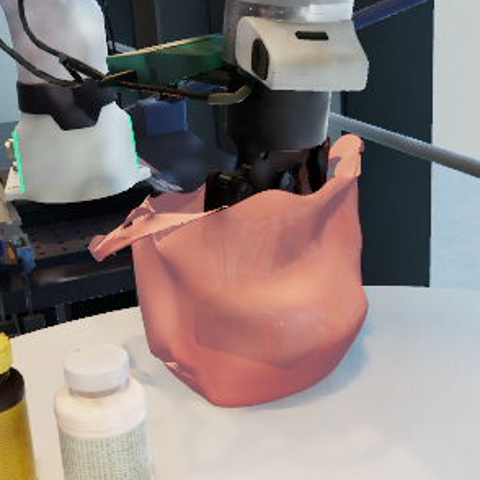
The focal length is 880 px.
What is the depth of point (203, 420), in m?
0.63
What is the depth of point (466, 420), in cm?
60.2
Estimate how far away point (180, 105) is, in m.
1.56
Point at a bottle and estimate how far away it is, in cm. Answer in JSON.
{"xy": [10, 467], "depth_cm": 52.5}
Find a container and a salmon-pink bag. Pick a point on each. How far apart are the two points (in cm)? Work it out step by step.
Container: pixel (97, 433), depth ≈ 50.3 cm
Salmon-pink bag: pixel (262, 325), depth ≈ 58.2 cm
Gap in the image plane ≈ 11.7 cm
Depth gap = 58.2 − 50.3 = 7.9 cm
Total distance = √(gap in the image plane² + depth gap²) = √(11.7² + 7.9²) = 14.1 cm
